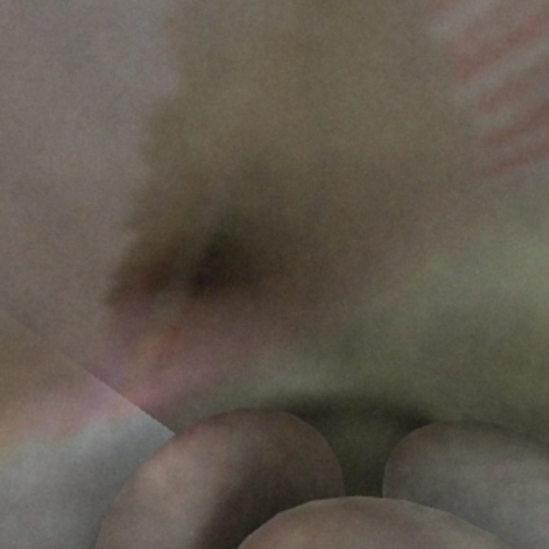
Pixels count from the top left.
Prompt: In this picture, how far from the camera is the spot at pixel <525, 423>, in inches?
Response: About 3.6 in from the camera.

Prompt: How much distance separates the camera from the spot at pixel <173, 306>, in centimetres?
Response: I'd estimate 7.7 cm.

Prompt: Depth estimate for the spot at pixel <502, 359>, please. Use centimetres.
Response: Approximately 8.1 cm.

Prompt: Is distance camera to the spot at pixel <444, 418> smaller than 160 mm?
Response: yes

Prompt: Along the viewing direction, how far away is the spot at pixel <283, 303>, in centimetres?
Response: It's roughly 8.1 cm from the lens.

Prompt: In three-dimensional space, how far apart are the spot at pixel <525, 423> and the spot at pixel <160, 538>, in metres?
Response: I'd say 0.081 m.

